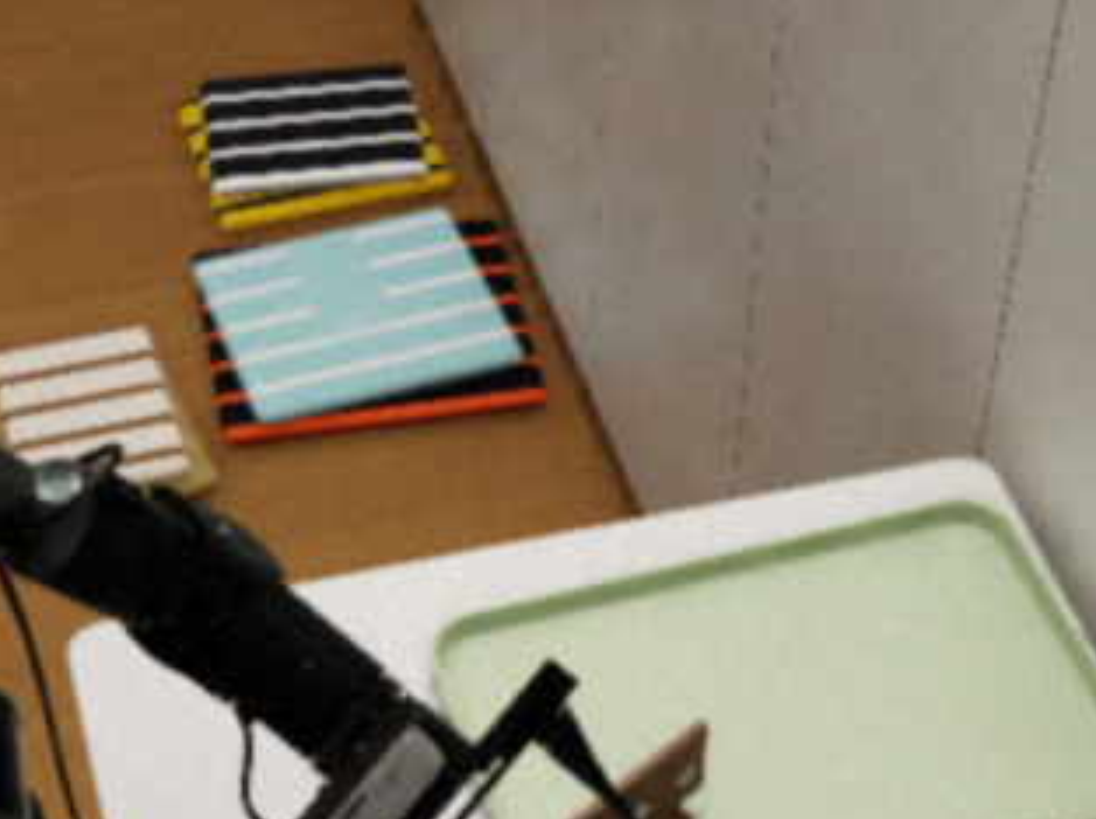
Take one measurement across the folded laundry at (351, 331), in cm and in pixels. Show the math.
True size ≈ 33.8 cm
Edges: (210, 356), (521, 302)
Size in pixels = √((521 − 210)² + (356 − 302)²) = 316 px
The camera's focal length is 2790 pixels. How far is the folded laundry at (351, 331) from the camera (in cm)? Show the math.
Distance from the camera = focal length × true size / size in pixels = 2790 × 33.8 / 316 = 298.4 cm
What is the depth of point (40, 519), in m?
1.205
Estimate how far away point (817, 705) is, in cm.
165.1
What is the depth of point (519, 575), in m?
1.723
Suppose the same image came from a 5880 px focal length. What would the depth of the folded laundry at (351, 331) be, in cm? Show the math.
Distance from the camera = focal length × true size / size in pixels = 5880 × 33.8 / 316 = 628.9 cm
